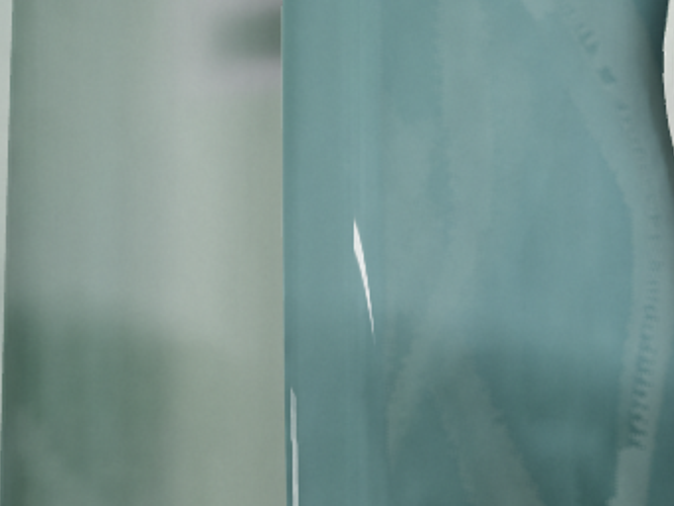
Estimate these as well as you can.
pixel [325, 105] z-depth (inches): 5
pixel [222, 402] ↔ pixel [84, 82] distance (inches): 2
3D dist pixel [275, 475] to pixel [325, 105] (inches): 3
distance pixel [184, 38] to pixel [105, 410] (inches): 2
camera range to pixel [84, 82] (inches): 5
